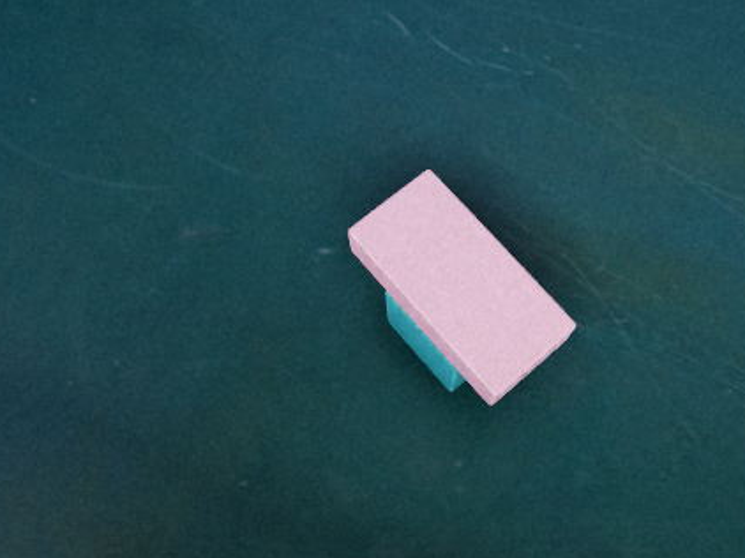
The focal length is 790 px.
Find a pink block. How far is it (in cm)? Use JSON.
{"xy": [456, 251], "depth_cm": 20.4}
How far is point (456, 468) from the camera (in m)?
0.229
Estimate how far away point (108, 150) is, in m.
0.256
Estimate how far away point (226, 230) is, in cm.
24.9
